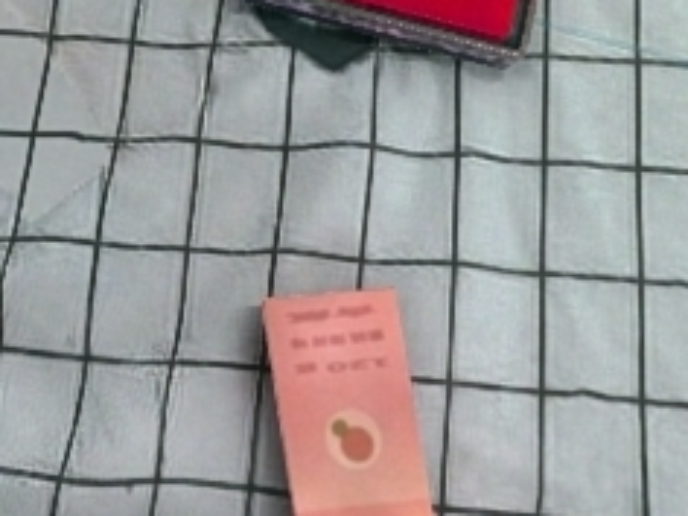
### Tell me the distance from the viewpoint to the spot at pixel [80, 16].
23.1cm

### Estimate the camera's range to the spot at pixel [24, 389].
20.8cm

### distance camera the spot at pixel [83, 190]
22.1cm

